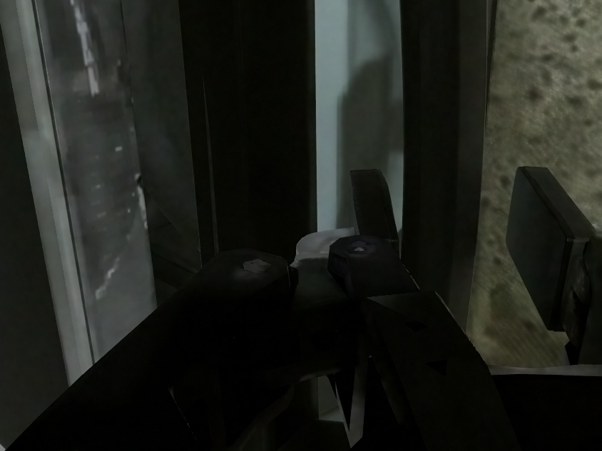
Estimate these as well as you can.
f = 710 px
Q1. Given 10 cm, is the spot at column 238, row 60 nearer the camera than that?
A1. nope

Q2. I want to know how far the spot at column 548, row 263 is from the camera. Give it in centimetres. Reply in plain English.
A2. Along the camera's viewing axis, the spot at column 548, row 263 is 14.1 cm out.

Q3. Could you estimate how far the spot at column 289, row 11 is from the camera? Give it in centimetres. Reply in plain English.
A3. The depth of the spot at column 289, row 11 is 15.0 cm.

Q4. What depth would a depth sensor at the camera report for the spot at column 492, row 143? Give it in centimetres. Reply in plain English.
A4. From the viewpoint of this photo, the spot at column 492, row 143 is 34.0 cm away.

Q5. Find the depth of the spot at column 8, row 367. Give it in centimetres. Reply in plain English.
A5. From where the picture was taken, the spot at column 8, row 367 is about 27.0 cm away.

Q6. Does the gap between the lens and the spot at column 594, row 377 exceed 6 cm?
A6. yep

